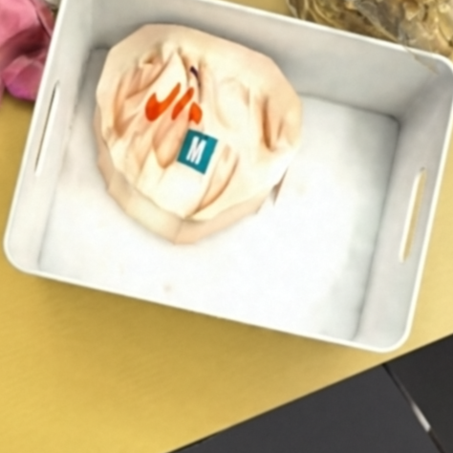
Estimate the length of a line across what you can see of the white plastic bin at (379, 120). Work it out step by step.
Actual size ~ 39.2 cm
Edges: (33, 115), (434, 209)
Apparent size = sqrt((434 - 33)**2 + (209 - 115)**2) = 412 px
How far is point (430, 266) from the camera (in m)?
1.02
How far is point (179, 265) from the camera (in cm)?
99.2
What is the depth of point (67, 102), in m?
0.95
